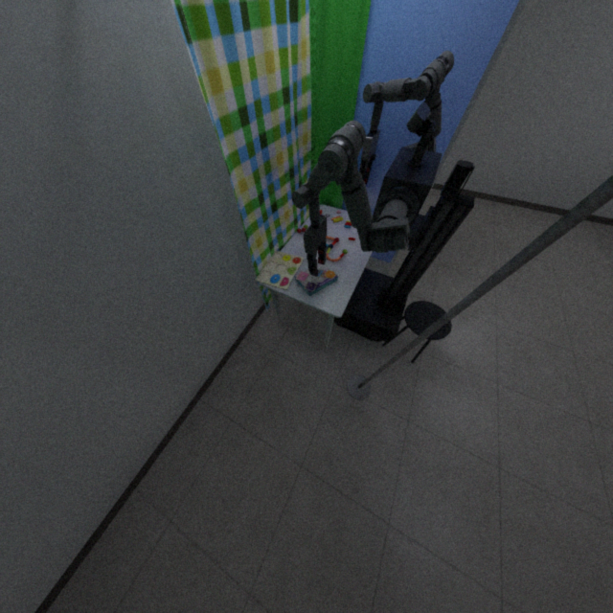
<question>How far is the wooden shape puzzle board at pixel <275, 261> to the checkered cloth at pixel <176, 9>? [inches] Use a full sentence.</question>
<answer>The real-world distance between the wooden shape puzzle board at pixel <275, 261> and the checkered cloth at pixel <176, 9> is approximately 37.5 inches.</answer>
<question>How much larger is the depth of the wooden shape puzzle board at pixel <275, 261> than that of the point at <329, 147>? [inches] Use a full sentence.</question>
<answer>Along the optical axis, the wooden shape puzzle board at pixel <275, 261> lies beyond the point at <329, 147> by 33.1 inches.</answer>
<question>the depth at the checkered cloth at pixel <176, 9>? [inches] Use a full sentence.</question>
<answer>The distance from the camera to the checkered cloth at pixel <176, 9> is 17.4 inches.</answer>
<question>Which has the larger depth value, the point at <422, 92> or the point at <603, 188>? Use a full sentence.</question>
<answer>Comparing the point at <603, 188> and the point at <422, 92>, the more distant object is the point at <422, 92>.</answer>
